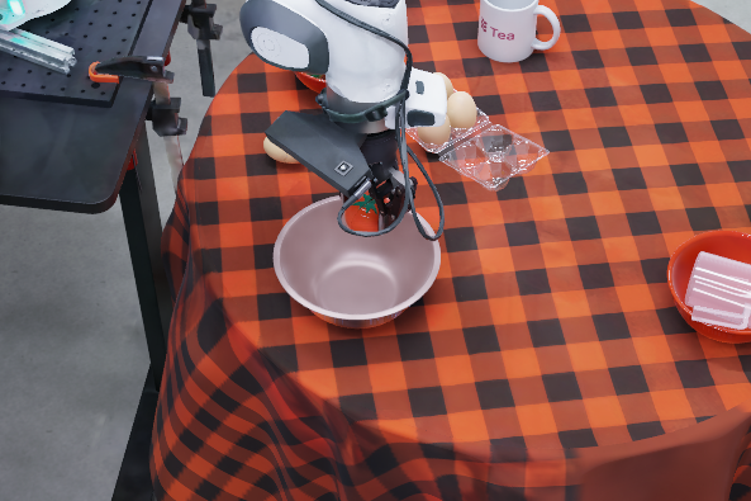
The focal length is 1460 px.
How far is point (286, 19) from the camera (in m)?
1.510
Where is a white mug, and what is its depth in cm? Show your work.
Position in the image: (505, 39)
Edge pixels: (478, 18), (556, 18)
Apparent span = 556 − 478 = 78 px
Real span ≈ 11.2 cm
Depth = focal length × real span ÷ apparent span = 1460 × 11.2 ÷ 78 = 209.6 cm
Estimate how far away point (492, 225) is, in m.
1.896
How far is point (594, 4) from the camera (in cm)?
220.7
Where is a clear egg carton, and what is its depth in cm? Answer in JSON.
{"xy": [498, 154], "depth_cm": 192.3}
